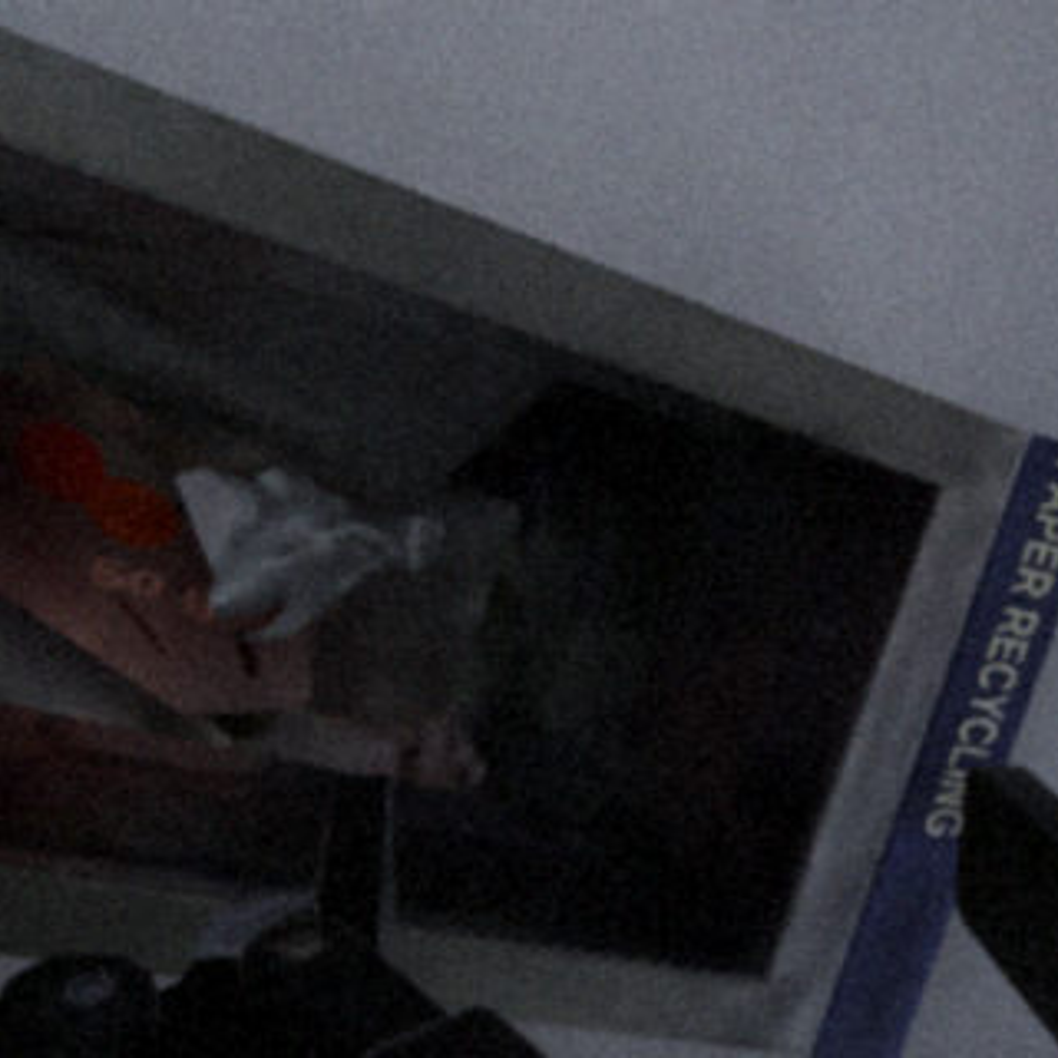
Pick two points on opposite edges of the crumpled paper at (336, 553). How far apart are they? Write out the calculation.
Real size ≈ 7.1 cm
Edges: (205, 553), (438, 553)
Apparent size = 438 - 205 = 233 px
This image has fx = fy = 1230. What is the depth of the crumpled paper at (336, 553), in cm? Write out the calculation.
Distance from the camera = focal length × real size / apparent size = 1230 × 7.1 / 233 = 37.5 cm
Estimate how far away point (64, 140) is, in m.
0.213
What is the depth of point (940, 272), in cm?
27.8
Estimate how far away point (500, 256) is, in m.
0.242
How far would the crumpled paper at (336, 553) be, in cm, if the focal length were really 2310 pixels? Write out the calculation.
Distance from the camera = focal length × real size / apparent size = 2310 × 7.1 / 233 = 70.4 cm
